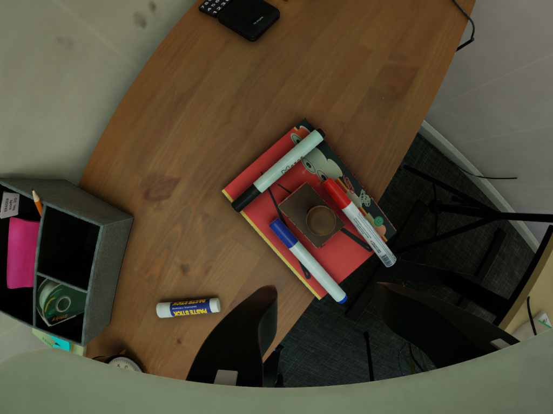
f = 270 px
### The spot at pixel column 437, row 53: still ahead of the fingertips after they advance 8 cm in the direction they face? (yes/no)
yes

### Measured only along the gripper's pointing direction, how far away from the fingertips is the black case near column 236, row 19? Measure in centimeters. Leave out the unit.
15.5

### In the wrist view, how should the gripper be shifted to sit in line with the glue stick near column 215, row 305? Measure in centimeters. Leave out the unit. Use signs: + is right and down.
(-10.4, +7.8)

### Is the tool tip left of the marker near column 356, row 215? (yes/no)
yes

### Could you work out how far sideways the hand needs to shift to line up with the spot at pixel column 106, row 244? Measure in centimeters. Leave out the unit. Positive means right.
-22.1

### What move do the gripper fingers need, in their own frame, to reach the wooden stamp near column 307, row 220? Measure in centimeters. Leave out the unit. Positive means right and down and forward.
(-0.2, -3.5, +9.0)

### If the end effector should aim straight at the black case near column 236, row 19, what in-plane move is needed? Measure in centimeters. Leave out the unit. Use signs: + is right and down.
(-8.1, -28.7)

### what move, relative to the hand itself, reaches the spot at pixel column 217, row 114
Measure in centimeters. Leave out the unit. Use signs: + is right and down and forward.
(-10.0, -15.7, +17.2)

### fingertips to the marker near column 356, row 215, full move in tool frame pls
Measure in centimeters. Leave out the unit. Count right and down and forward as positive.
(+6.1, -3.4, +14.8)

